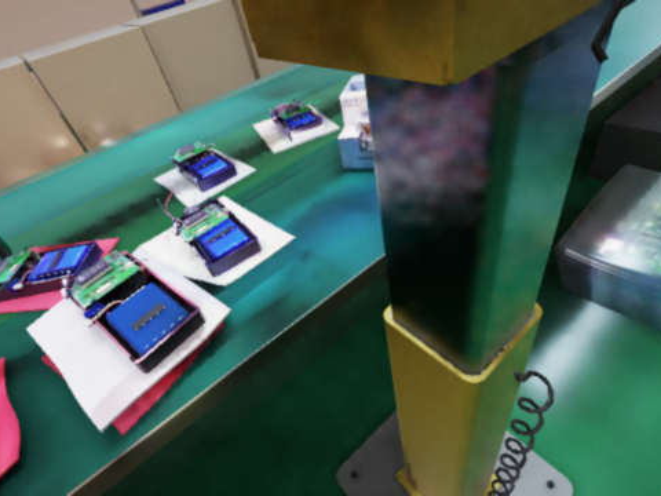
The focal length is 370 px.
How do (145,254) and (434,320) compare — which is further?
(145,254)

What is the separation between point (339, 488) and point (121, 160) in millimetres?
1174

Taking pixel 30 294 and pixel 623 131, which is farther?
pixel 623 131

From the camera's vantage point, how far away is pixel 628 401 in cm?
107.9

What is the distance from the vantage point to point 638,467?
0.96 meters

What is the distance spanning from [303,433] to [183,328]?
2.836 ft

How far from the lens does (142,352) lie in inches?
17.57

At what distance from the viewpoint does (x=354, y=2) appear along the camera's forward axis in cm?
17.4

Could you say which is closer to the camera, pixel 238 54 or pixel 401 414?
pixel 401 414

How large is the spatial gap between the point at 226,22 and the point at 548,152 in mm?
2662

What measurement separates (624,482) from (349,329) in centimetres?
88.8

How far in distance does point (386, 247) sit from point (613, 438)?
1059 mm

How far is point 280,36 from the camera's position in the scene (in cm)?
23.4

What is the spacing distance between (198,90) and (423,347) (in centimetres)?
251.8

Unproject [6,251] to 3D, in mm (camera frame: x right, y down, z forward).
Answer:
(-428, 5, 476)

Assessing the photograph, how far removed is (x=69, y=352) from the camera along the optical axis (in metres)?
0.49

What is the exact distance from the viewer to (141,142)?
3.985 feet

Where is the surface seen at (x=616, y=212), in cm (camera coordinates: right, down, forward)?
(104.2, -12.7, 135.0)

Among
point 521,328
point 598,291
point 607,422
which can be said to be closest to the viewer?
point 521,328

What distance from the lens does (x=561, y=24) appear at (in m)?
0.19

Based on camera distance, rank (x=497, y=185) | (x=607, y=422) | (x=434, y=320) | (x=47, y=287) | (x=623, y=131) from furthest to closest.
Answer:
1. (x=623, y=131)
2. (x=607, y=422)
3. (x=47, y=287)
4. (x=434, y=320)
5. (x=497, y=185)

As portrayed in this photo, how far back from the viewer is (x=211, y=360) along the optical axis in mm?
503

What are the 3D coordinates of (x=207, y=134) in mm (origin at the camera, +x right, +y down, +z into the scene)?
(-393, -360, 1155)
